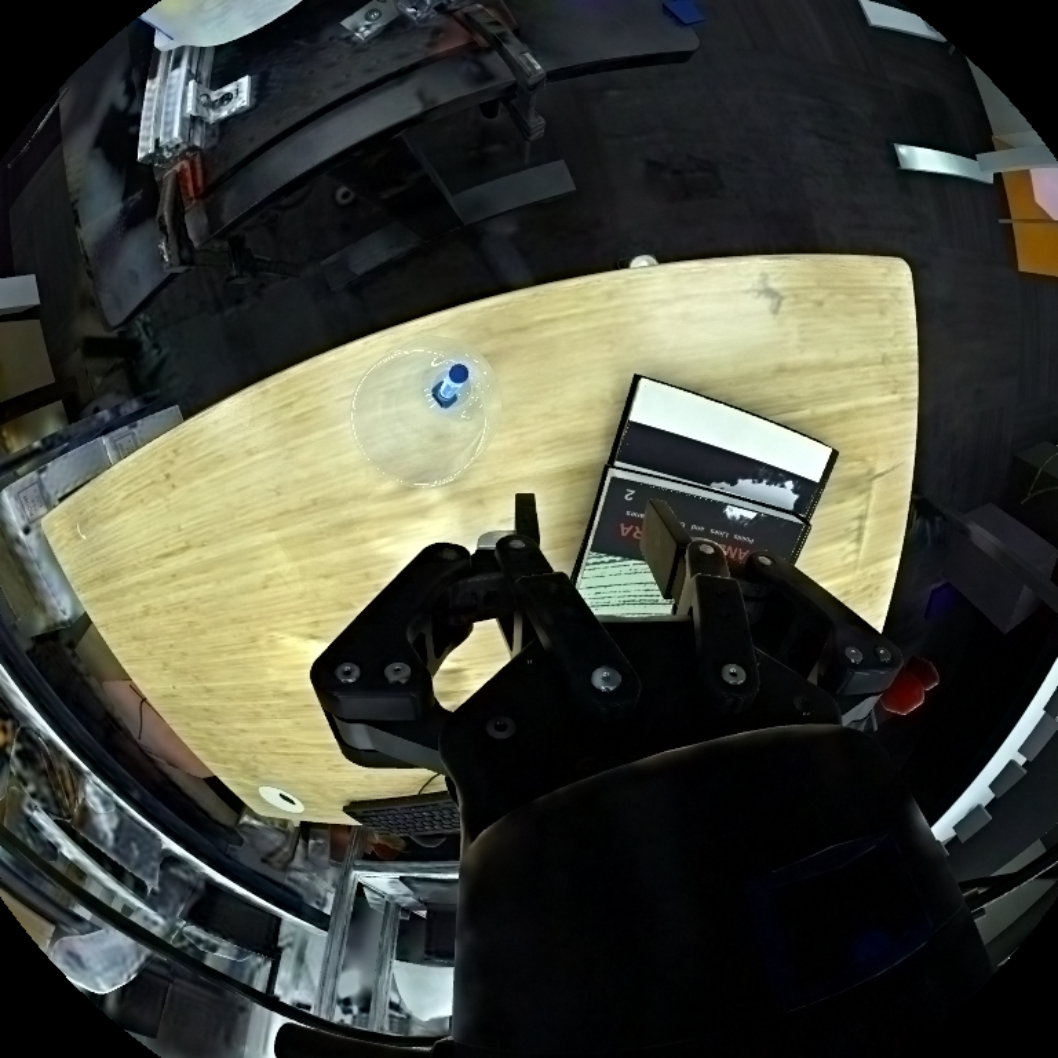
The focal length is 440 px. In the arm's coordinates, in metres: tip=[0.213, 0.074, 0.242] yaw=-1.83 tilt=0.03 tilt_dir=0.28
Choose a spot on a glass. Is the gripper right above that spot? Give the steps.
Glass: at (393, 391)
Where the gripper would land: (555, 412)
Error right in the picture ≈ -0.116 m
Error up in the picture ≈ 0.026 m
Picture right, in the arm's axes = (cos(yaw), sin(yaw)) = (cos(-1.83), sin(-1.83)) = (-0.256, -0.967)
Picture up, in the arm's axes = (-sin(yaw), cos(yaw)) = (0.967, -0.256)
Move = error right × picture right + error up × picture up = -0.116 × (-0.256, -0.967) + 0.026 × (0.967, -0.256) = (0.055, 0.106) m
Goal = tip + move = (0.213, 0.074) + (0.055, 0.106) = (0.268, 0.180) m
Distance to move = √(0.055² + 0.106²) = 0.119 m
Lined up (within 0.02 m)? 0.119 ≥ 0.02, so no
